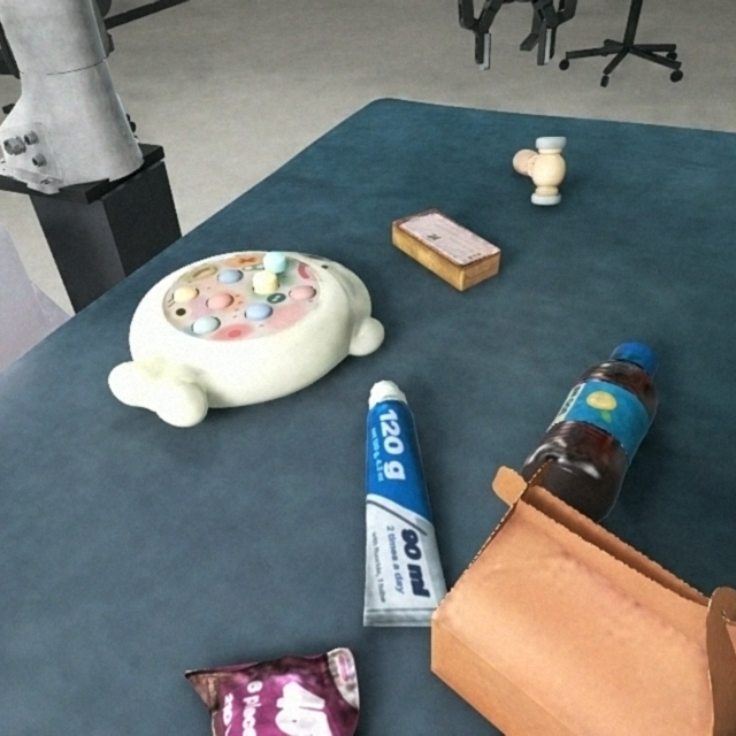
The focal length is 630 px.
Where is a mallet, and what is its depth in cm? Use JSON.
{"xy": [533, 163], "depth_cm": 76.2}
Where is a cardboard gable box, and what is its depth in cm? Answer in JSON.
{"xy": [536, 605], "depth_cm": 28.1}
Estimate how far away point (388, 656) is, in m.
0.350
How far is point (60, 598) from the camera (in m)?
0.391
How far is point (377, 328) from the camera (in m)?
0.548
